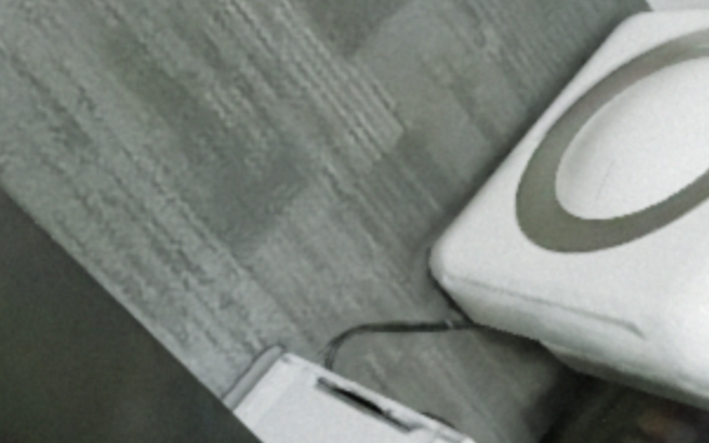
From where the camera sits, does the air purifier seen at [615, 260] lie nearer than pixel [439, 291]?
Yes.
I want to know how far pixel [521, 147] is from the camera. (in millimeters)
1667
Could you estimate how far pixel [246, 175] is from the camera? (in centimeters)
154.7
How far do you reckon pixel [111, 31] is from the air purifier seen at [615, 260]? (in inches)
21.2
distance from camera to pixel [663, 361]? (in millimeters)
1347
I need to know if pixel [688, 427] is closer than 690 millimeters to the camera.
No.
